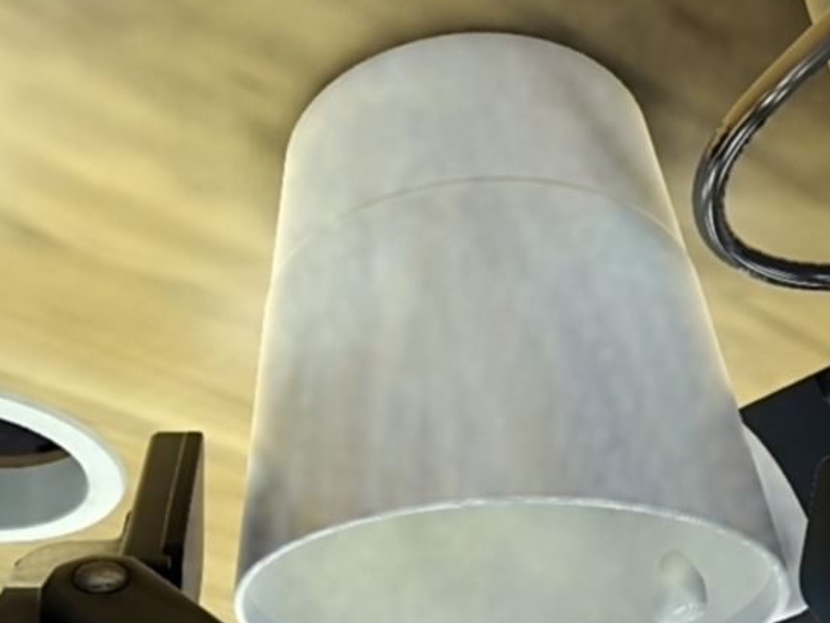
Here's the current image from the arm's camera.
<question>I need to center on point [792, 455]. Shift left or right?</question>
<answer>right</answer>
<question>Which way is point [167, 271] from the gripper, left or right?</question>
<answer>left</answer>
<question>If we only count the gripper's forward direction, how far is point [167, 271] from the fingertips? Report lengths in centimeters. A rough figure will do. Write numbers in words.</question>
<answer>six centimetres</answer>
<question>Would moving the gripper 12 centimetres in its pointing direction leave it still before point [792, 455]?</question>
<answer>yes</answer>
